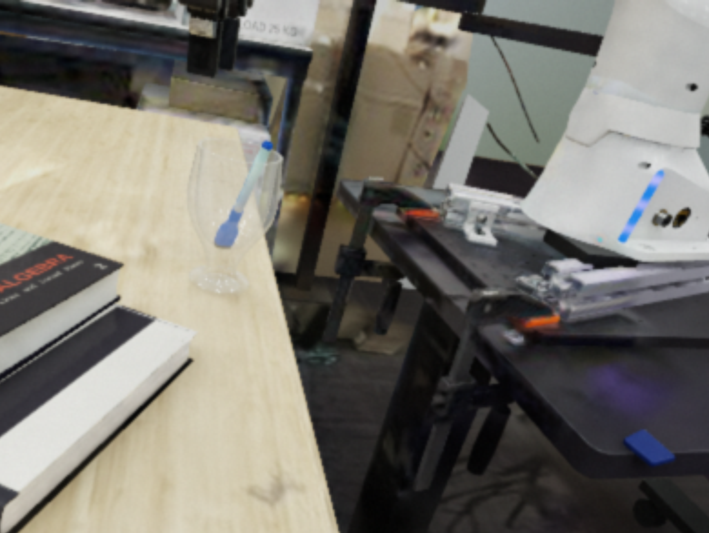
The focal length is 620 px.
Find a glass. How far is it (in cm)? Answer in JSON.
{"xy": [228, 191], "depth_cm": 54.0}
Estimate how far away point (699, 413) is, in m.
0.503
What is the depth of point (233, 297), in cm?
60.8
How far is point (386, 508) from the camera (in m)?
0.848
